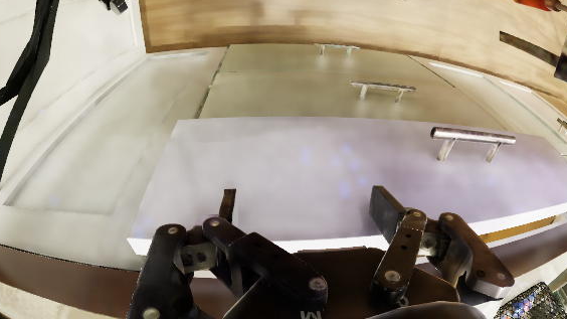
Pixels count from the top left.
Pixel (30, 220) — how much sideways and how much up or down to line up in mm?
Answer:
Left 283 mm, then down 50 mm.
Sideways adjustment for pixel (256, 177) in mm?
Answer:
Left 31 mm.
Along the line the hand is pointing, how far ahead of the fingertips does pixel (261, 90) lie in mm?
Answer:
303 mm.
Sideways and up-down adjustment to point the claw at pixel (261, 90) in mm?
Answer:
Left 24 mm, then up 52 mm.
Would the hand remain short of pixel (256, 177) following a 45 mm forward move along its axis?
Answer:
No.
How far in the gripper's pointing direction does pixel (30, 220) lie beyond the fingertips in mm?
Answer:
20 mm.
